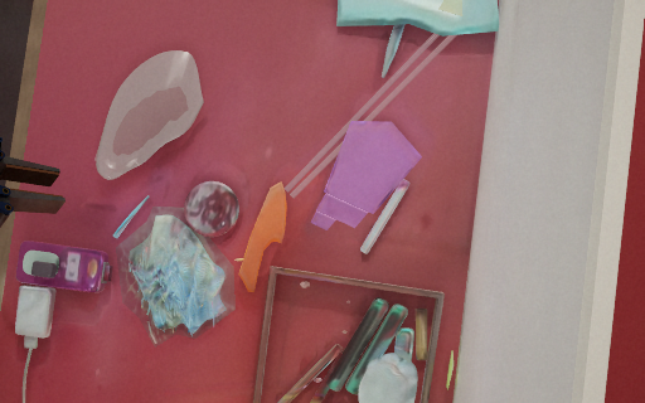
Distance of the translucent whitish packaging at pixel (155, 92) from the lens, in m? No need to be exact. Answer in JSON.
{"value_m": 1.3}
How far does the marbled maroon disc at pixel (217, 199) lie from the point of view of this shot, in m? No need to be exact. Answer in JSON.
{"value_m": 1.3}
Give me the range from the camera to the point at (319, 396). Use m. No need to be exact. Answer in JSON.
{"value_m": 1.3}
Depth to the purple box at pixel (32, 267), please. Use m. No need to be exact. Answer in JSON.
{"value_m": 1.2}
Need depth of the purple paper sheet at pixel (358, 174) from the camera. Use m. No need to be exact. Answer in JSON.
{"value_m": 1.3}
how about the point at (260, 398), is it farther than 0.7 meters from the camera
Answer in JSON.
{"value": true}
